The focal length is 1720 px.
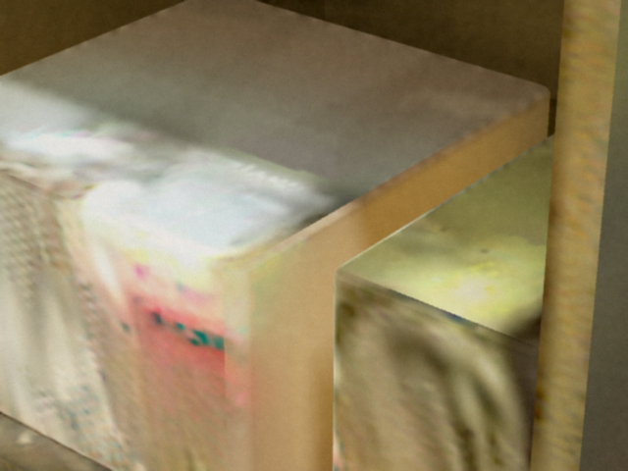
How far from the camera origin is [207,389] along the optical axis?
699 millimetres

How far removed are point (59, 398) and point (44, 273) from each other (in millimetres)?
64

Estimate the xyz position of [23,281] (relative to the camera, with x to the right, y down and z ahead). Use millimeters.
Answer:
(-127, 20, 753)

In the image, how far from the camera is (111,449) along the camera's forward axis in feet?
2.489

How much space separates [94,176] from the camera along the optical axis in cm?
73.4

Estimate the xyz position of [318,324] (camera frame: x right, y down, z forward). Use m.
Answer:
(0.002, 0.037, 0.716)

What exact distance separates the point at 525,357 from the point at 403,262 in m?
0.073

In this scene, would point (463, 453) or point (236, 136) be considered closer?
point (463, 453)

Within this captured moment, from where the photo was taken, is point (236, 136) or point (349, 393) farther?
point (236, 136)

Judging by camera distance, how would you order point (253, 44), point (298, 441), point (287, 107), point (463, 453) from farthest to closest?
point (253, 44)
point (287, 107)
point (298, 441)
point (463, 453)

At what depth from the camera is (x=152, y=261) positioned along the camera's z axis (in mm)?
691

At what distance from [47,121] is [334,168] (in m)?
0.139

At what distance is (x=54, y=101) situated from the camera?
80.3 centimetres

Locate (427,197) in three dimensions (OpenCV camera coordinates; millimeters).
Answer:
(50, -17, 754)

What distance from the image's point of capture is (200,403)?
2.314 ft

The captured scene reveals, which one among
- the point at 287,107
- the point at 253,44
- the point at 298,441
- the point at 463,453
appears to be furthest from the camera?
the point at 253,44

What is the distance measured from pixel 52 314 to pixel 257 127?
0.409 ft

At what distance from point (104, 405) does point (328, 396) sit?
0.321 ft

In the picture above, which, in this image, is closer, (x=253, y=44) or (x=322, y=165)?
(x=322, y=165)

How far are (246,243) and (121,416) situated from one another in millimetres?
113

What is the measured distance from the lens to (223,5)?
913mm

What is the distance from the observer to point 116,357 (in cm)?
73.1

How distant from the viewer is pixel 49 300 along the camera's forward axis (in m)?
0.746
